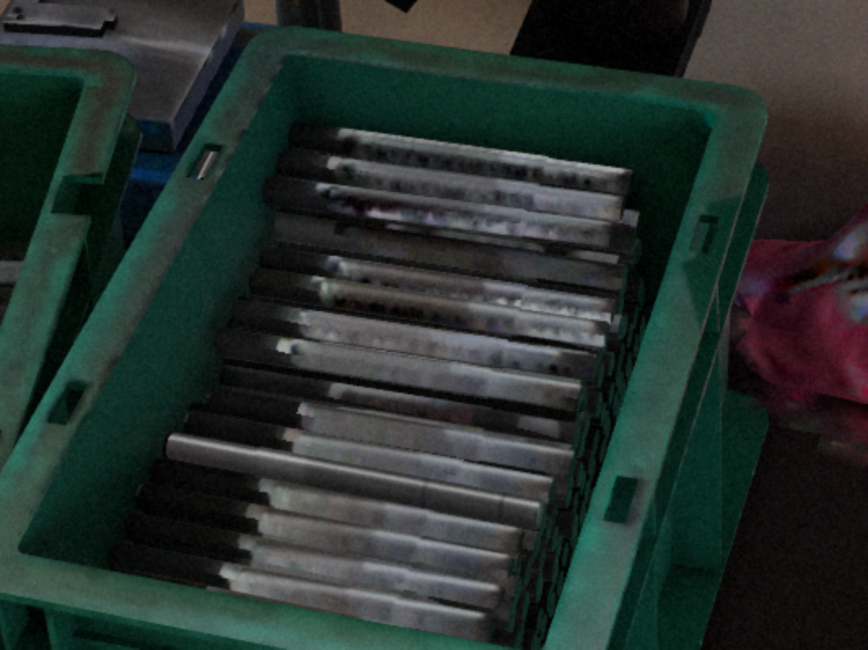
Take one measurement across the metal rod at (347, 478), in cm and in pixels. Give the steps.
Physical span ≈ 13.9 cm
Edges: (166, 444), (542, 515)
Span in pixels = √((542 - 166)² + (515 - 444)²) = 383 px
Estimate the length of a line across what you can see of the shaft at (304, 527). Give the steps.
Physical span ≈ 13.8 cm
Edges: (136, 496), (514, 566)
Span in pixels = √((514 - 136)² + (566 - 496)²) = 384 px
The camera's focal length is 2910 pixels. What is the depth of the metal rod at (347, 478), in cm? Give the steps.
Distance = focal length · physical span / span in pixels = 2910 · 13.9 / 383 = 105.6 cm
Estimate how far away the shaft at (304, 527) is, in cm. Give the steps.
Distance = focal length · physical span / span in pixels = 2910 · 13.8 / 384 = 104.6 cm
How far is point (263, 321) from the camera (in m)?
1.08
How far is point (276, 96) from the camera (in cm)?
113.0
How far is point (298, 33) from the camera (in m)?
1.15
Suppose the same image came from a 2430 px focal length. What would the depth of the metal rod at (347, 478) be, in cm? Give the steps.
Distance = focal length · physical span / span in pixels = 2430 · 13.9 / 383 = 88.2 cm
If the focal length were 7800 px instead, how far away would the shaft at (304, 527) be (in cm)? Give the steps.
Distance = focal length · physical span / span in pixels = 7800 · 13.8 / 384 = 280.3 cm
